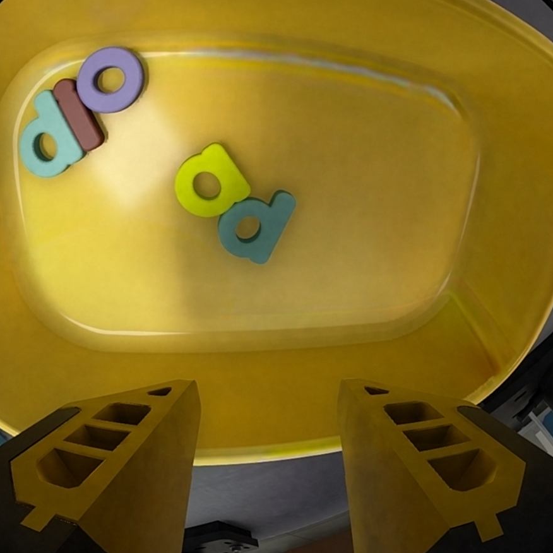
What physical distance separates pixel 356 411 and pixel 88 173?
0.119 metres

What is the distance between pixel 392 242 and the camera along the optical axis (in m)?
0.149

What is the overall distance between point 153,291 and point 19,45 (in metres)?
0.111

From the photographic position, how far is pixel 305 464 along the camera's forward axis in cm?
24.0

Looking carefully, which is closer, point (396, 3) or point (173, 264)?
point (396, 3)

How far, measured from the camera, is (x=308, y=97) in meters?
0.111

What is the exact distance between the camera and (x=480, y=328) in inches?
5.67

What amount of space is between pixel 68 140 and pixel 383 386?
4.98 inches

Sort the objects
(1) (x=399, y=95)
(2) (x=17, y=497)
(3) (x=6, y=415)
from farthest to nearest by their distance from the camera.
(1) (x=399, y=95) > (3) (x=6, y=415) > (2) (x=17, y=497)

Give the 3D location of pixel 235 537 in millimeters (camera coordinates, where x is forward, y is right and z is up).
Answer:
(268, -38, -269)

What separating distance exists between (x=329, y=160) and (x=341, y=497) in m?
0.333

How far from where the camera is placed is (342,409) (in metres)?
0.088

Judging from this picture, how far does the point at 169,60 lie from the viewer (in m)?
0.095

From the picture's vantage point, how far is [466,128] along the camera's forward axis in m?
0.127

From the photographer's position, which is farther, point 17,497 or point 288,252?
point 288,252

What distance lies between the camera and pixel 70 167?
0.343 ft

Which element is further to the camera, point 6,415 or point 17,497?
point 6,415

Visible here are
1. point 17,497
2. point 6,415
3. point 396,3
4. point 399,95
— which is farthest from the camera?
point 399,95

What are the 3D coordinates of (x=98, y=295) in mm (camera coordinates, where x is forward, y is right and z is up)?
(132, -78, -9)

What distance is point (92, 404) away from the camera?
65mm

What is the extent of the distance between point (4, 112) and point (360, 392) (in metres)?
0.151

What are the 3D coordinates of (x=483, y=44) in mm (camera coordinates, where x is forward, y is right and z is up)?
(69, 64, 68)

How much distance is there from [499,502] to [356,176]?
0.122 m
